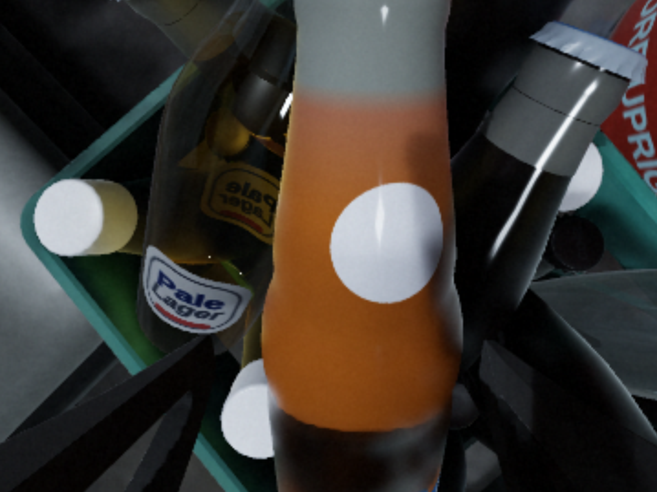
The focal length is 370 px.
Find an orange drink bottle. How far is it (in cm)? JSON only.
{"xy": [357, 304], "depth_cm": 6.7}
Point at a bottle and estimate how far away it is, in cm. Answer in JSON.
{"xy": [74, 229], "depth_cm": 14.0}
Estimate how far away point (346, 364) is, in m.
0.071
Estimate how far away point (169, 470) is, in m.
0.085
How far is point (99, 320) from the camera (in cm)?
16.4
